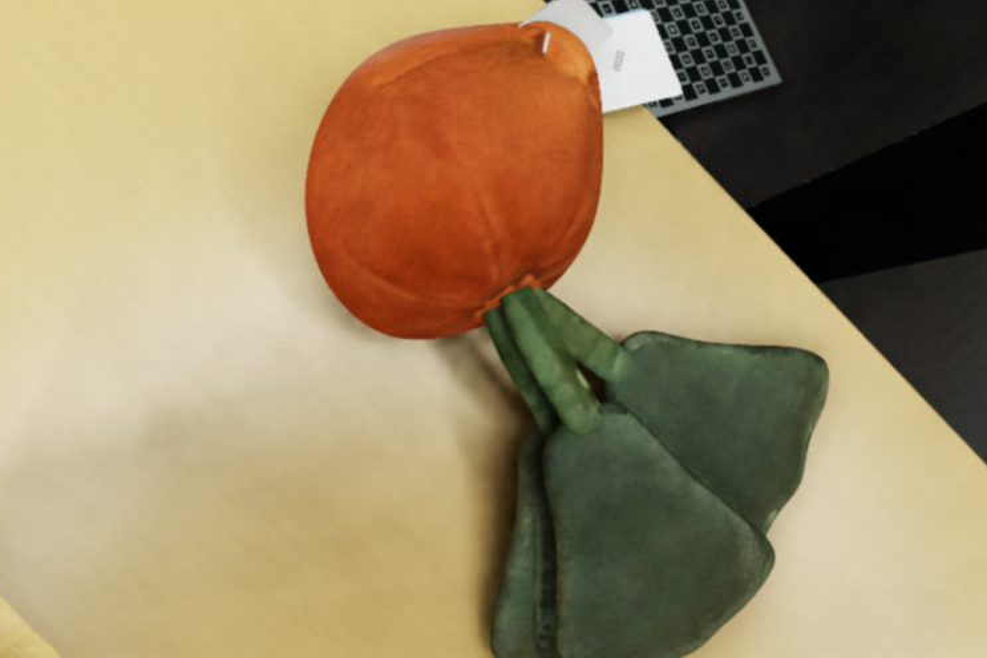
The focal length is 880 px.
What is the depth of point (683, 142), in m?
1.08
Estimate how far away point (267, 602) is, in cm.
25.2
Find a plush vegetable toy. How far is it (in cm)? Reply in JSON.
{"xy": [452, 136], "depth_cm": 20.0}
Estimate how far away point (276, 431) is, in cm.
25.7
